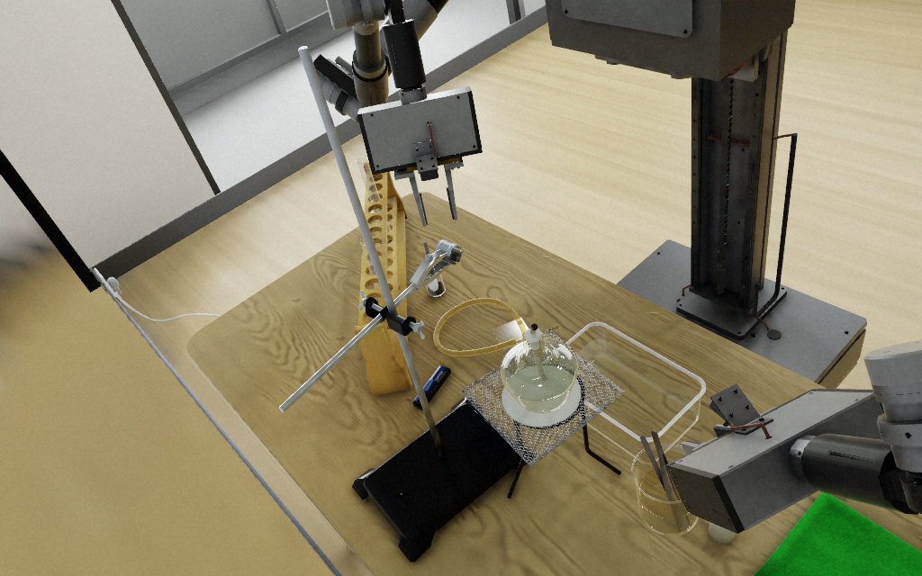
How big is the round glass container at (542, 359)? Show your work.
Physical span ≈ 9.0 cm
Edge pixels: (512, 347), (568, 397)
Span in pixels = √((568 − 512)² + (397 − 347)²) = 75 px
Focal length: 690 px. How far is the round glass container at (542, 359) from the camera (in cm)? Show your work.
Depth = focal length × physical span / span in pixels = 690 × 9.0 / 75 = 82.8 cm
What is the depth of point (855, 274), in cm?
207.9
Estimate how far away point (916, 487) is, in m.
0.382
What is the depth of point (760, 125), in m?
1.205
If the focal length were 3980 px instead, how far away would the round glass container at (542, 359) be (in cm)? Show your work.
Depth = focal length × physical span / span in pixels = 3980 × 9.0 / 75 = 477.6 cm
